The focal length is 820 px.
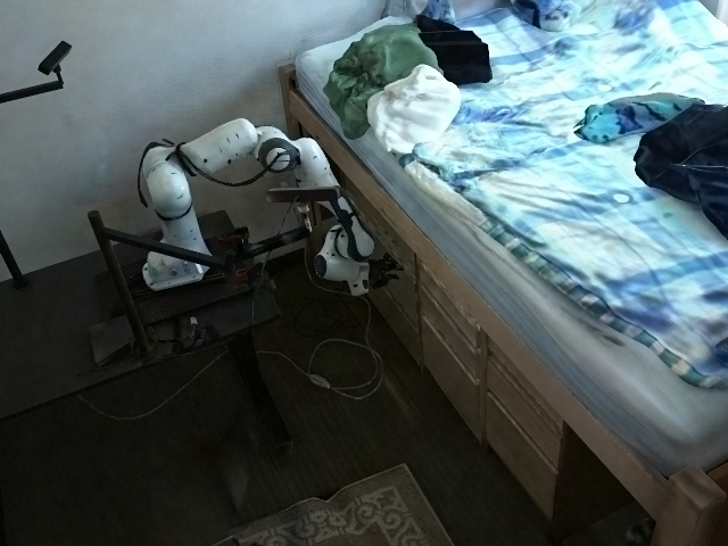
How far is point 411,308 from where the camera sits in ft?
10.067

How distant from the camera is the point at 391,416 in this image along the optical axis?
10.099ft

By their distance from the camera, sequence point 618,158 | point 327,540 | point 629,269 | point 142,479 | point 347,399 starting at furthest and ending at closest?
point 347,399, point 142,479, point 327,540, point 618,158, point 629,269

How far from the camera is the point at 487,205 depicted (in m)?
2.203

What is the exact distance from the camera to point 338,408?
3124 millimetres

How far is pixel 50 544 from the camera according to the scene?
2.773 meters

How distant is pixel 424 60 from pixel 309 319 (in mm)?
1283

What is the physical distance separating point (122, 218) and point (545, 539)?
1954 millimetres

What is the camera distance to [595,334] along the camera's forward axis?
1.863 metres

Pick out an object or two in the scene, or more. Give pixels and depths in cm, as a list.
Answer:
- green cloth [383, 50]: 265.6 cm
- black clothing [449, 51]: 269.5 cm
- white towel [408, 122]: 247.4 cm
- teal cloth [623, 114]: 240.2 cm

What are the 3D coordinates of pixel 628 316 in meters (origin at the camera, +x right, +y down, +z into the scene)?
(0.598, 0.099, 1.859)

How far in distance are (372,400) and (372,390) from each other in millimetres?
51

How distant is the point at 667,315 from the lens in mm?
1837

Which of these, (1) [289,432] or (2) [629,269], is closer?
(2) [629,269]

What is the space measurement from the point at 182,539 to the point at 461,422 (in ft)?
3.490

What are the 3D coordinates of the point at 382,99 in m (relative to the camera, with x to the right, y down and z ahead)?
(0.059, -0.541, 2.564)

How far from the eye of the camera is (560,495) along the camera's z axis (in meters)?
2.478

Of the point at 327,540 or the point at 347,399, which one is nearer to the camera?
the point at 327,540
